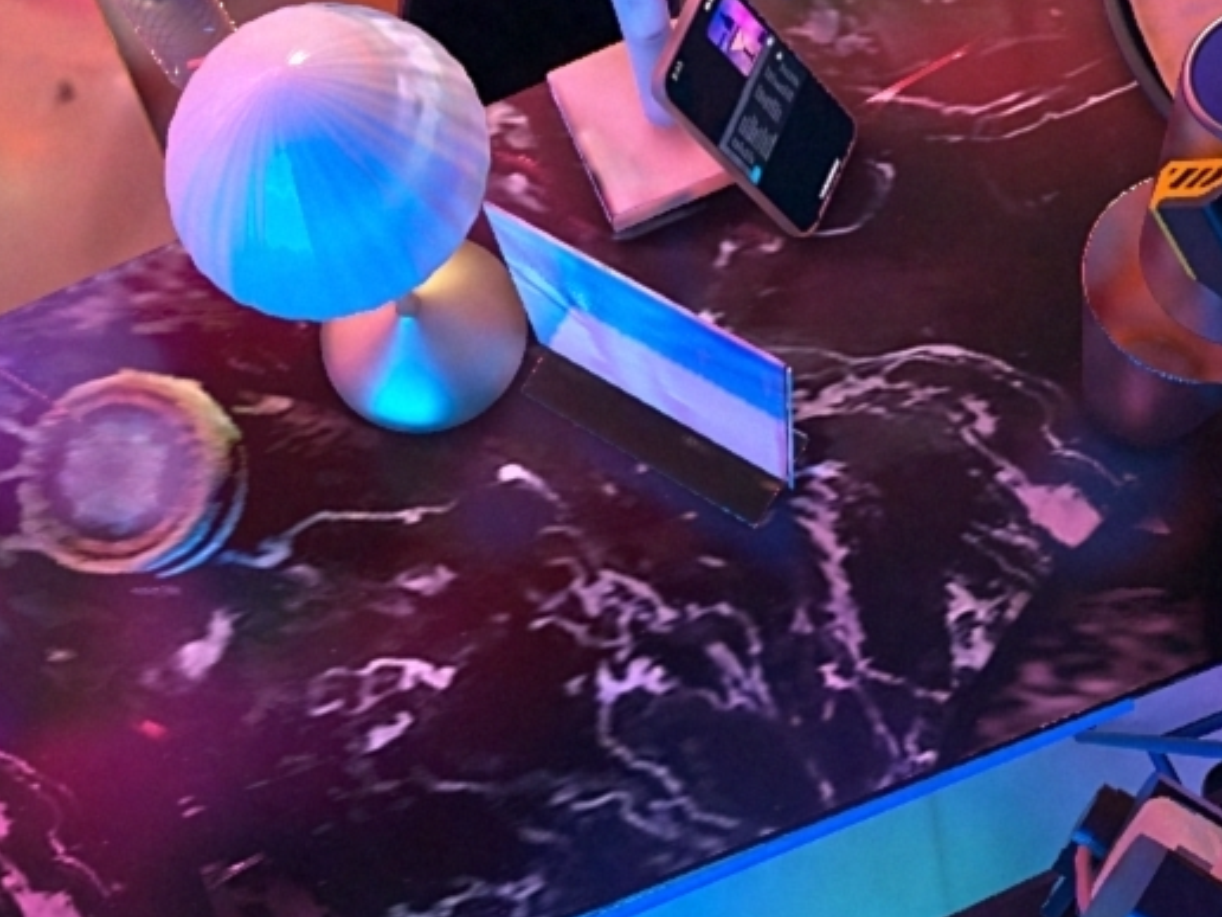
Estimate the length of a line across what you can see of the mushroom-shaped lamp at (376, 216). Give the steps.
Real size ≈ 12.8 cm
Endpoints: (189, 254), (485, 194)
Apparent size = √((485 − 189)² + (254 − 194)²) = 302 px
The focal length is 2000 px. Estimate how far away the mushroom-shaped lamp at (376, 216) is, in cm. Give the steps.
Depth = focal length × real size ÷ apparent size = 2000 × 12.8 ÷ 302 = 84.8 cm
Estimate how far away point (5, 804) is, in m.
1.036
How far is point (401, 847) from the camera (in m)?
0.986
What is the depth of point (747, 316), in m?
1.040
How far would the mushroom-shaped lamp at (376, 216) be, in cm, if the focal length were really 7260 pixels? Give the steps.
Depth = focal length × real size ÷ apparent size = 7260 × 12.8 ÷ 302 = 307.7 cm
